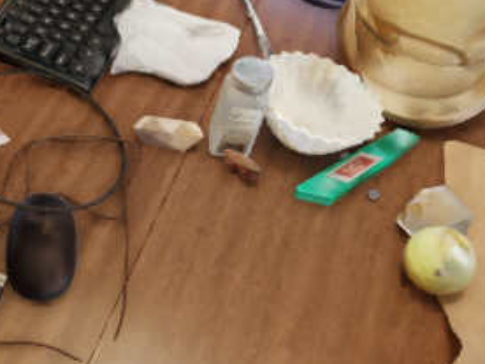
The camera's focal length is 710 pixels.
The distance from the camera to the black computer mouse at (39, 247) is 619 mm.
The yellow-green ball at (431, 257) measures 63 mm across.
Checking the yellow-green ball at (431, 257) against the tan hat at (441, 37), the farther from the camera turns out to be the tan hat.
